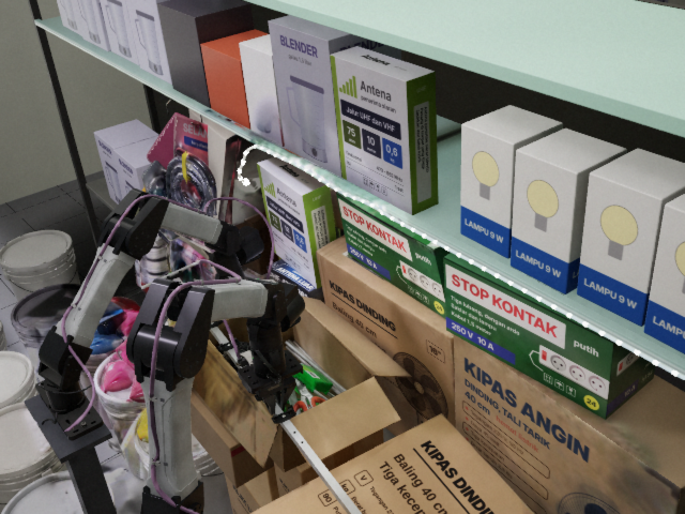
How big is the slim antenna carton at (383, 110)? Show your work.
Real span ≈ 26.1 cm
Edge pixels: (382, 54), (386, 202)
Span in pixels = √((386 − 382)² + (202 − 54)²) = 148 px
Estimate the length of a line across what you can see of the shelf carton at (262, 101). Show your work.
Real span ≈ 21.3 cm
Edge pixels: (254, 38), (268, 139)
Span in pixels = √((268 − 254)² + (139 − 38)²) = 102 px
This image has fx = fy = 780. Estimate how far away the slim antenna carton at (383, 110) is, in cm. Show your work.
Depth = focal length × real span ÷ span in pixels = 780 × 26.1 ÷ 148 = 137.6 cm
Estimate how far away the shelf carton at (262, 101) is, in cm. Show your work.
Depth = focal length × real span ÷ span in pixels = 780 × 21.3 ÷ 102 = 162.9 cm
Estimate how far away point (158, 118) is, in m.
3.166
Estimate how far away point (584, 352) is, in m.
1.136
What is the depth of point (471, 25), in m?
1.214
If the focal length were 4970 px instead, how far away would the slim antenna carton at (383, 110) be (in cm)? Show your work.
Depth = focal length × real span ÷ span in pixels = 4970 × 26.1 ÷ 148 = 876.5 cm
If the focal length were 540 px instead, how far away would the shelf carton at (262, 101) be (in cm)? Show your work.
Depth = focal length × real span ÷ span in pixels = 540 × 21.3 ÷ 102 = 112.8 cm
